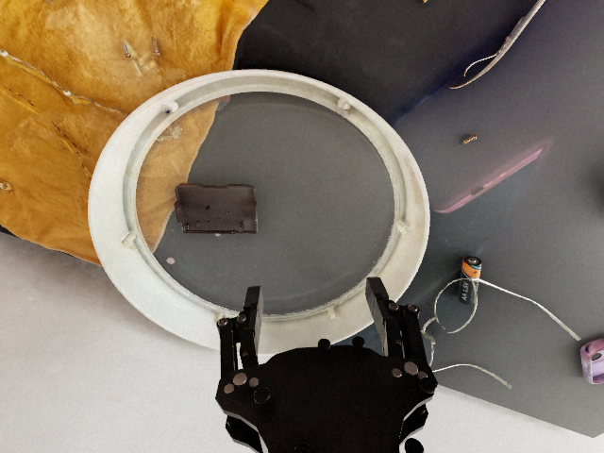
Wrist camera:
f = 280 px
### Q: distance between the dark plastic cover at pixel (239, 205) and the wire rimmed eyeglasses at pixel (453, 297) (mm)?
~204 millimetres

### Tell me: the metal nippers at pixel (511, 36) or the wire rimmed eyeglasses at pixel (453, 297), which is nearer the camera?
Closer: the metal nippers

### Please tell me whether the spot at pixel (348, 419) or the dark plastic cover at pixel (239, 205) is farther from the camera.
The dark plastic cover at pixel (239, 205), I'd say.

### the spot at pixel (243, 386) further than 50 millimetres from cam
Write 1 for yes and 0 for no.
1

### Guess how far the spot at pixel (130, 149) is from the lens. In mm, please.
The camera is 181 millimetres from the spot at pixel (130, 149).

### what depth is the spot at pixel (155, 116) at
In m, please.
It's 0.174 metres away.

